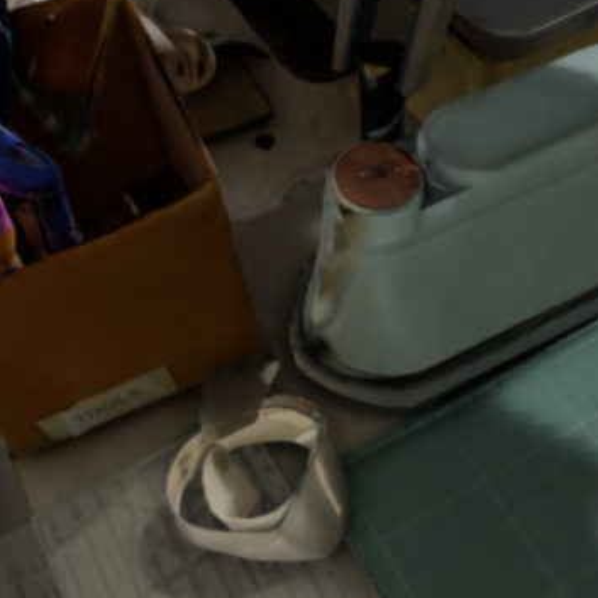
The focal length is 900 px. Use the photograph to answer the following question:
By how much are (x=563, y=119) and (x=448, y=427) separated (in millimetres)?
139

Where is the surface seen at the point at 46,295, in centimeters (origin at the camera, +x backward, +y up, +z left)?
(-31.0, 0.1, 8.6)

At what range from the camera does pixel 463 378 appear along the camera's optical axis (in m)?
0.40

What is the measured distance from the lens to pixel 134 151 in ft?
1.45

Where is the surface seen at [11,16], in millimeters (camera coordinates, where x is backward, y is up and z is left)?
(-366, 116, 118)

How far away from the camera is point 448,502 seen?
37.2cm

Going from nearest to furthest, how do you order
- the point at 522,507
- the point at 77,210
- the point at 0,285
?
the point at 0,285, the point at 522,507, the point at 77,210

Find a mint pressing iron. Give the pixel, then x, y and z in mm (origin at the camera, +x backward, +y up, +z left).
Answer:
(434, 295), at (-360, 2, -54)

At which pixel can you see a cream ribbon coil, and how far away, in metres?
(300, 519), 0.352 metres

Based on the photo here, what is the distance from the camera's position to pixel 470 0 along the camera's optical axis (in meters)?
0.40

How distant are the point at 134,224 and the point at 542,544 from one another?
20.2cm

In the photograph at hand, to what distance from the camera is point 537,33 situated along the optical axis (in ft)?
1.26

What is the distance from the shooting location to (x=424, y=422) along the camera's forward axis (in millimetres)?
391

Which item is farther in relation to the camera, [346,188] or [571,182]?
[571,182]

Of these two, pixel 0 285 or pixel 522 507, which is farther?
pixel 522 507

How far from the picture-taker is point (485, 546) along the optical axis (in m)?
0.36

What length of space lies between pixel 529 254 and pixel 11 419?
22.0 cm

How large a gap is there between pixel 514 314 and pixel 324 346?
82 millimetres

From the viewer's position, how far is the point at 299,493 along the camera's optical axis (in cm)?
35.1
